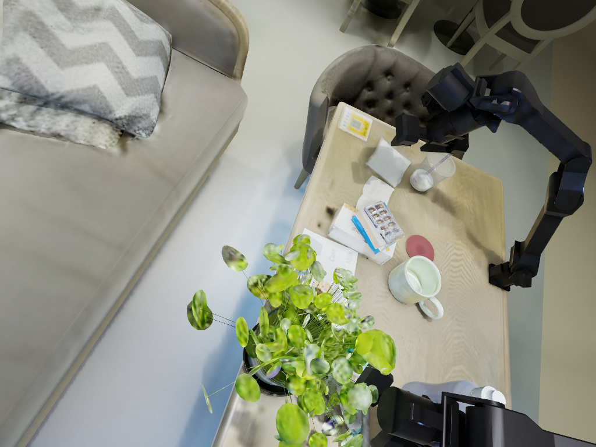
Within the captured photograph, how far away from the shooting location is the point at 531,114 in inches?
23.97

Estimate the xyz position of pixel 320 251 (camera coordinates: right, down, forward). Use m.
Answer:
(0.056, 0.067, 0.859)

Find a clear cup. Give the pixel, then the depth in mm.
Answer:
(419, 176), 1015 mm

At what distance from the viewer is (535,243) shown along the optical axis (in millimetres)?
826

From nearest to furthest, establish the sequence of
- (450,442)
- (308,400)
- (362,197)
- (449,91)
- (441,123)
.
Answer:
(450,442) → (308,400) → (449,91) → (441,123) → (362,197)

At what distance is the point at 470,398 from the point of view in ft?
1.494

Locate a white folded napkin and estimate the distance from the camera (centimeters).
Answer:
[382, 158], 105.7 centimeters

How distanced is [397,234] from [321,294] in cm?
32.2

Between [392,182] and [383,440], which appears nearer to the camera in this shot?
[383,440]

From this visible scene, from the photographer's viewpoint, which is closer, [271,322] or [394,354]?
[394,354]

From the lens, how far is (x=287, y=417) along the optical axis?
0.448m

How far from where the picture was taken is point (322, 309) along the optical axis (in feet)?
1.940

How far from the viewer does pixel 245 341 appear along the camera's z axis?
0.495m

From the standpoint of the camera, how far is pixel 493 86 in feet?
2.033

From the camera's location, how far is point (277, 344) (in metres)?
0.477

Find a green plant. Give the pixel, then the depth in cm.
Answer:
(296, 355), 54.5 cm

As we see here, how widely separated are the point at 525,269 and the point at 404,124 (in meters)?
0.501

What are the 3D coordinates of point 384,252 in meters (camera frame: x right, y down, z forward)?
(0.210, 0.070, 0.854)

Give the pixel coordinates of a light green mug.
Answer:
(420, 279)

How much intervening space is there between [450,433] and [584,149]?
0.545m

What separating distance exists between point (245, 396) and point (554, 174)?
28.64 inches
